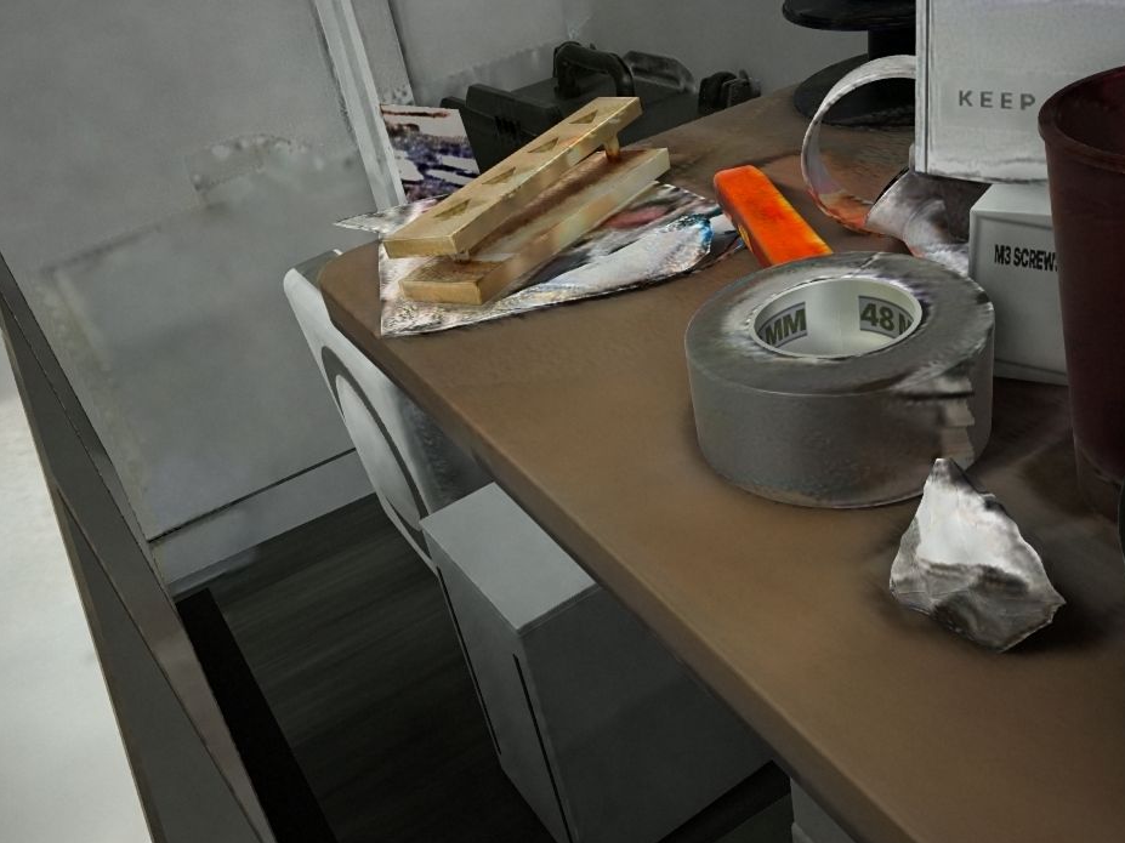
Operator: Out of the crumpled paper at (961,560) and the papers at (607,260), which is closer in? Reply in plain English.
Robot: The crumpled paper is closer.
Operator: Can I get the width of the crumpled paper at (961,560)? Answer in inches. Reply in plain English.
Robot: About 1.9 inches.
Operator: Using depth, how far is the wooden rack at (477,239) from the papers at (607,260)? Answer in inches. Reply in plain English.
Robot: Just about 2.8 inches.
